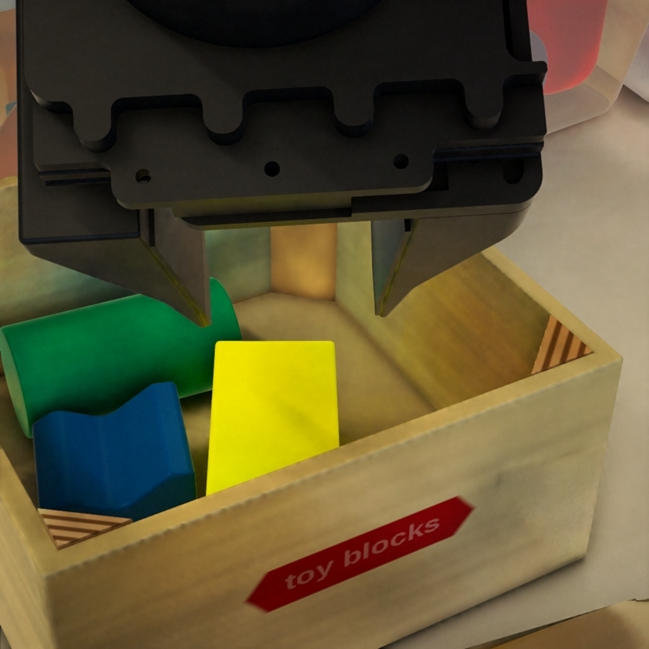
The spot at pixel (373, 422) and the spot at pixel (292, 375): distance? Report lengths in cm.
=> 4.2
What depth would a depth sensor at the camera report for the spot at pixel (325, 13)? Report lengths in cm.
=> 20.3
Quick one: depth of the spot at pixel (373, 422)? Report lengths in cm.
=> 36.0
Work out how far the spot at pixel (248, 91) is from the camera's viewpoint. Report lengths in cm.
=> 20.8
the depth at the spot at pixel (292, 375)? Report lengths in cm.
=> 32.6
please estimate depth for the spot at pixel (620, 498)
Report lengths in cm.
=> 34.4
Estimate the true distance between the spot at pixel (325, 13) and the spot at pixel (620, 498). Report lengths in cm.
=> 18.4
